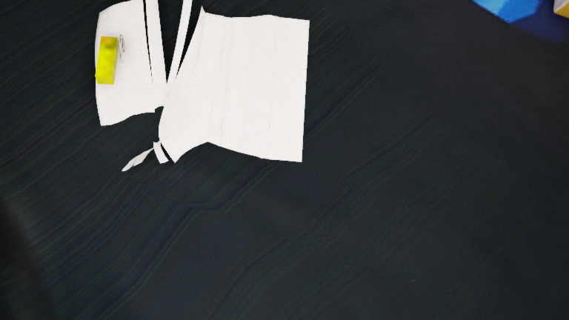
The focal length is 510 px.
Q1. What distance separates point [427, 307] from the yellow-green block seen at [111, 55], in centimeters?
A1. 29.8cm

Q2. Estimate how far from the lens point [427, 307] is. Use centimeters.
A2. 37.2cm

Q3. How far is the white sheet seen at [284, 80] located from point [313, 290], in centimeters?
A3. 16.1cm

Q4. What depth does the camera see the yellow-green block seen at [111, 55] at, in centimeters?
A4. 37.3cm

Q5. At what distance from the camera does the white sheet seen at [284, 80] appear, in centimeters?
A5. 39.9cm

